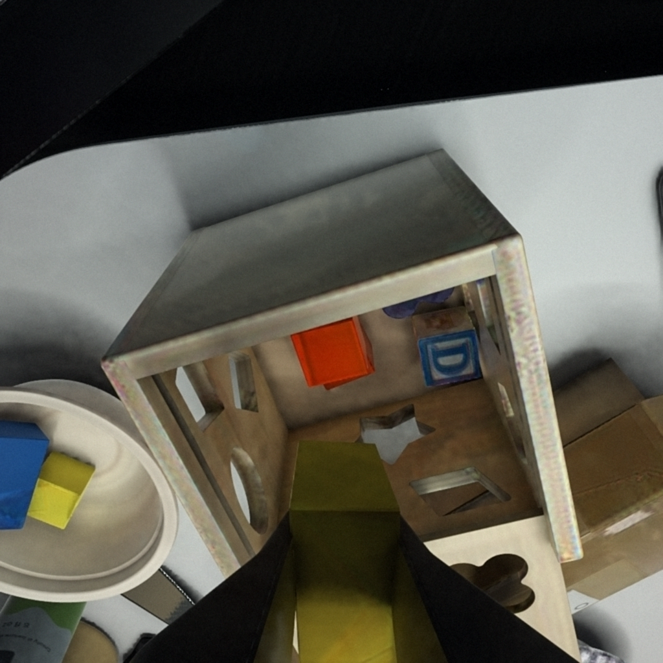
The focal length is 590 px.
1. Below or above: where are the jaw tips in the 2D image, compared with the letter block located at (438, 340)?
below
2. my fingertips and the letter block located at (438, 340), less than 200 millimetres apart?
yep
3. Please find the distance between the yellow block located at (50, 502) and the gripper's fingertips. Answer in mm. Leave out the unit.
271
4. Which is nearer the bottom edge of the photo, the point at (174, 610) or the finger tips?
the point at (174, 610)
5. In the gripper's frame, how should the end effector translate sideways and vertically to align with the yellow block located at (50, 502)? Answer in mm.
left by 176, down by 62
